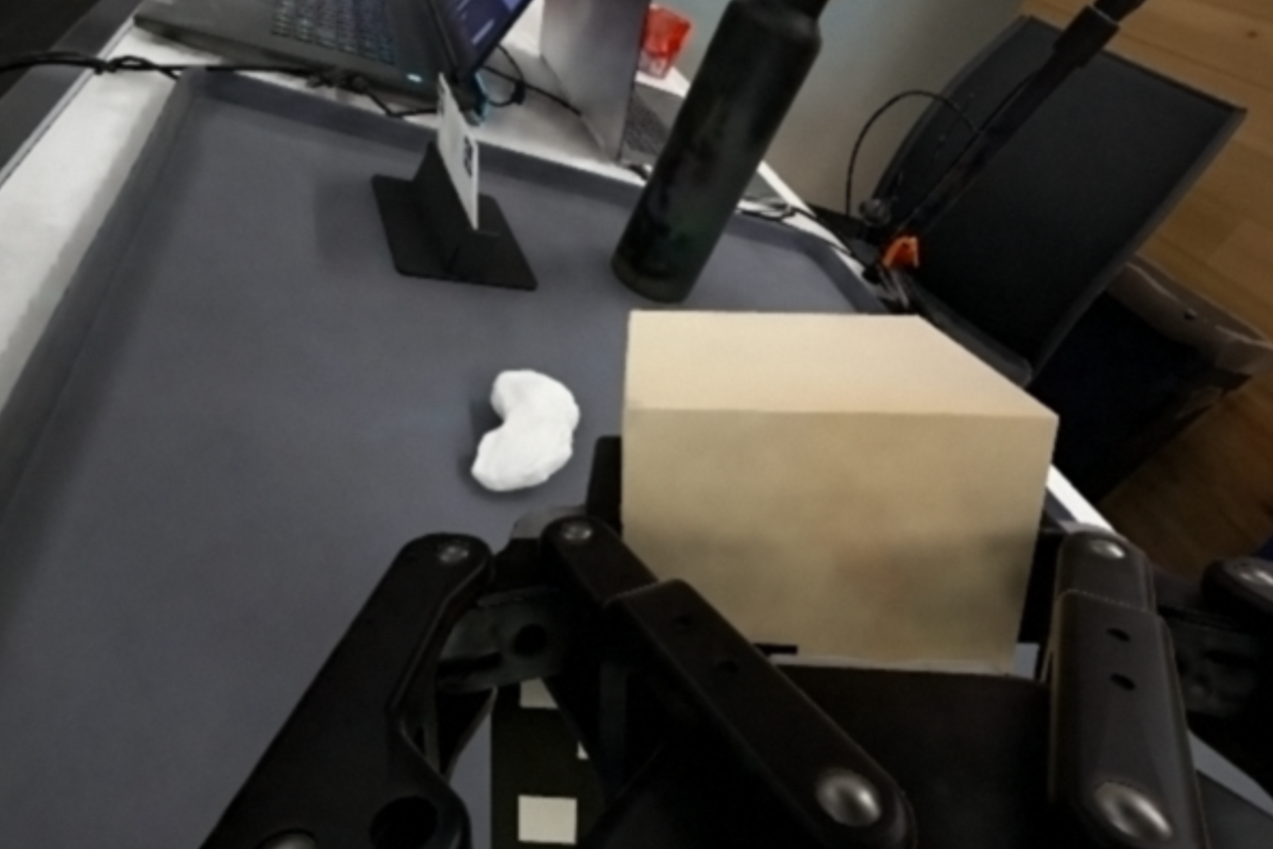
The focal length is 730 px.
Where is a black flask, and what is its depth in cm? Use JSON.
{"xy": [774, 28], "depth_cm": 46.9}
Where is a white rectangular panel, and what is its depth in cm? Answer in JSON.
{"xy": [459, 142], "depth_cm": 47.5}
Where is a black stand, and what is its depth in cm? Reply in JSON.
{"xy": [421, 213], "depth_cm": 53.4}
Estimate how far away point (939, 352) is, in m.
0.146
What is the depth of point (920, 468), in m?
0.118
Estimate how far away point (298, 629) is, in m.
0.261
